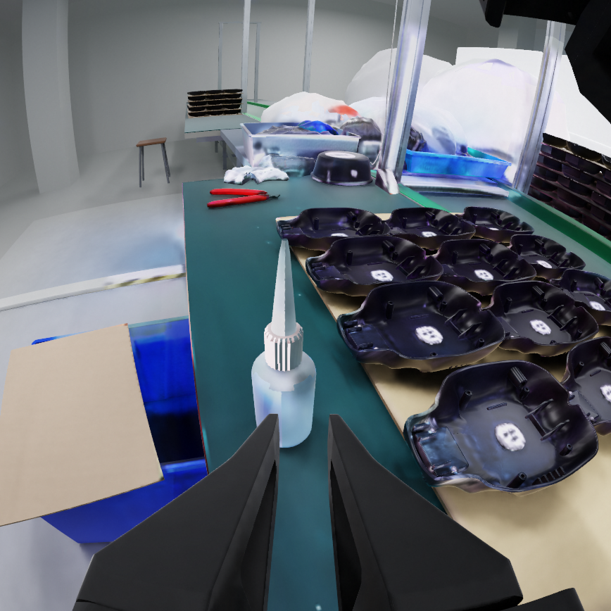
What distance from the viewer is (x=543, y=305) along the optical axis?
309 mm

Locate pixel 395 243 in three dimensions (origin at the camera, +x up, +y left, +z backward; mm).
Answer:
(68, -97, -375)

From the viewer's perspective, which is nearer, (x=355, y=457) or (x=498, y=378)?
(x=355, y=457)

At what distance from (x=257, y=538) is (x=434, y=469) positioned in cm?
11.2

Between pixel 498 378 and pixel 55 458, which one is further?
pixel 55 458

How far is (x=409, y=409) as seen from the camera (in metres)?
0.218

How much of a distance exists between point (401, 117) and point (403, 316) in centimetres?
50.5

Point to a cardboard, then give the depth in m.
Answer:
(60, 414), 0.599 m

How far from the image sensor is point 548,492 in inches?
6.30

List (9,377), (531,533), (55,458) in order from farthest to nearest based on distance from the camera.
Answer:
(9,377) > (55,458) > (531,533)

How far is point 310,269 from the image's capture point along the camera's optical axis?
33.2cm

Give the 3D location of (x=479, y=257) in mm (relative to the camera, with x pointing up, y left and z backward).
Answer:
(60, -208, -392)

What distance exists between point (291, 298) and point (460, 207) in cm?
67.2

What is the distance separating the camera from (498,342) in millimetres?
230

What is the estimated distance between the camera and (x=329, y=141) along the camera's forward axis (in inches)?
28.16

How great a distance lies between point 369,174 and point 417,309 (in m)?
0.460

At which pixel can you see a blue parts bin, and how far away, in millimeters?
(490, 164), 836 millimeters

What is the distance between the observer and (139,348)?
35.06 inches

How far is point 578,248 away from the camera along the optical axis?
1.928ft
